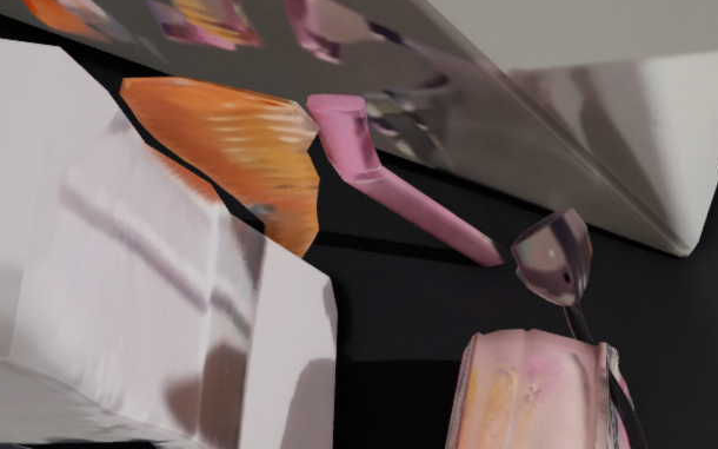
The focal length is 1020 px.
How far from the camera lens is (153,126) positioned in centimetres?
30.9

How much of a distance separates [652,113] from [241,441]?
0.207m

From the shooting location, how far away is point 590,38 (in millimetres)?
384

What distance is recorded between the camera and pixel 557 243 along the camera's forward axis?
0.288 m

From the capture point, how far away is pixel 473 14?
350 millimetres

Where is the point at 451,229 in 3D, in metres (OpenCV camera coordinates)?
(0.035, 0.002, 0.390)

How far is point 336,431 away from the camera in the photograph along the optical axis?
1.319 feet

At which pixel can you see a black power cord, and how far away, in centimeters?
(554, 244), 28.8 centimeters

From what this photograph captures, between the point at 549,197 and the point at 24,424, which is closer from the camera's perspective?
the point at 24,424

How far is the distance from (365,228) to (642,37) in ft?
0.449

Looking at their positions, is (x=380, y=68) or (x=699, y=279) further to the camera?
(x=699, y=279)

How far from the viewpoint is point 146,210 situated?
289 mm

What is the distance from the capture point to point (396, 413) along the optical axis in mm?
404

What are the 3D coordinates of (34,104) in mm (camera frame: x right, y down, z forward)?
(-77, -28, 243)

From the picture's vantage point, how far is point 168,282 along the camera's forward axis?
0.954 ft

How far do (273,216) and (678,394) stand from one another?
0.578ft

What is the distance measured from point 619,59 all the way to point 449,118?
2.72 inches

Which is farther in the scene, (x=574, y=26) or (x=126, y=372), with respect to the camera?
(x=574, y=26)
